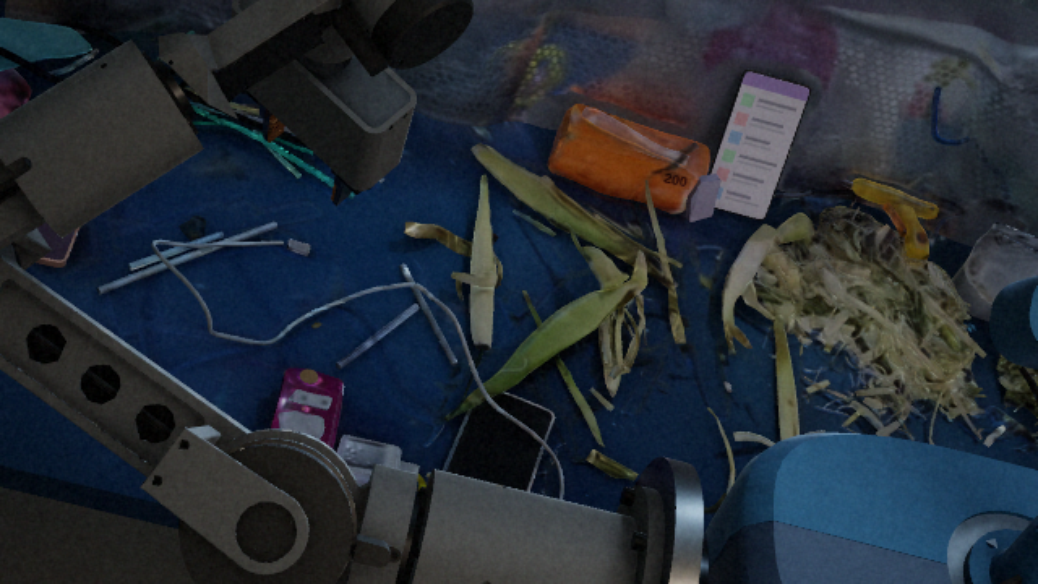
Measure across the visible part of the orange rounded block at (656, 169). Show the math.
True span ≈ 18.7 cm
Edge pixels: (555, 136), (718, 190)
Span in the image = √((718 - 555)² + (190 - 136)²) = 172 px
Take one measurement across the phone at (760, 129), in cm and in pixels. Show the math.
True span ≈ 16.3 cm
Edge pixels: (732, 214), (778, 78)
Span in the image = √((778 - 732)² + (214 - 78)²) = 144 px
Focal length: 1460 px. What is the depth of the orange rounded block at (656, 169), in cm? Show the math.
Depth = focal length · true span / span in the image = 1460 · 18.7 / 172 = 158.7 cm
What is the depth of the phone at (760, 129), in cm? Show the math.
Depth = focal length · true span / span in the image = 1460 · 16.3 / 144 = 165.3 cm
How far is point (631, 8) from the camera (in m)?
1.570
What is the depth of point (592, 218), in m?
1.576
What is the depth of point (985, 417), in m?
1.546
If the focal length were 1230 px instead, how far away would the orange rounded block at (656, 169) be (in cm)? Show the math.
Depth = focal length · true span / span in the image = 1230 · 18.7 / 172 = 133.7 cm
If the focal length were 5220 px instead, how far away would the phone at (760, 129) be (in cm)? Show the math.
Depth = focal length · true span / span in the image = 5220 · 16.3 / 144 = 590.9 cm
